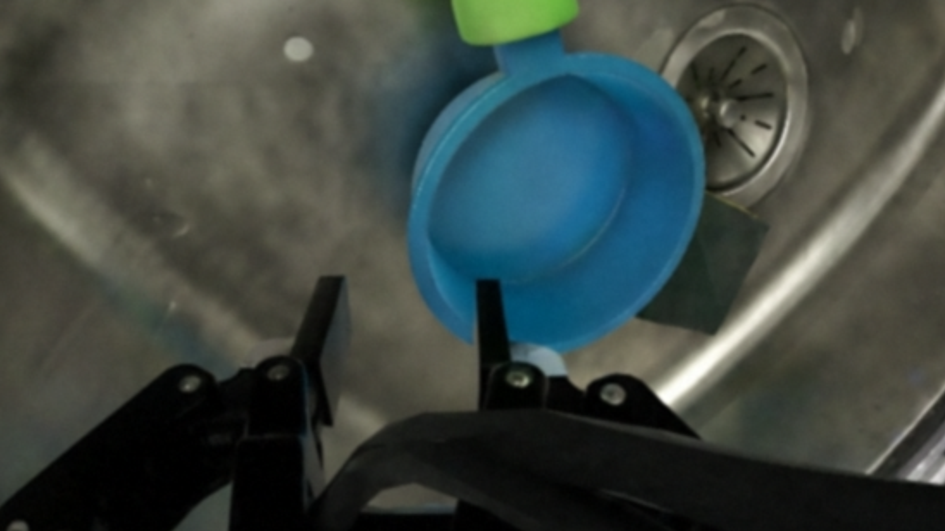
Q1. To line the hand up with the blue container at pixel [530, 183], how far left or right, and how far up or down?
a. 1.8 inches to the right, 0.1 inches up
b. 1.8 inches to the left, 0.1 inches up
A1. a. 1.8 inches to the right, 0.1 inches up

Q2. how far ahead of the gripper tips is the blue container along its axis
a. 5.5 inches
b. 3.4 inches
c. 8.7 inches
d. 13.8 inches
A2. b. 3.4 inches

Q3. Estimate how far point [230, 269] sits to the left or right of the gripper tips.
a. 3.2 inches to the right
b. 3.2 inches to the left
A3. b. 3.2 inches to the left

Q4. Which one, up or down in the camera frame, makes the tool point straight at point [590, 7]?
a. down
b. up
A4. b. up

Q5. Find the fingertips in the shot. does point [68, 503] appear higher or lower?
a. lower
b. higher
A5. a. lower

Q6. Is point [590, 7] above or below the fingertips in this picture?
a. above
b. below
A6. a. above

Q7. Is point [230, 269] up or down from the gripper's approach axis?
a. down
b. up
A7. a. down

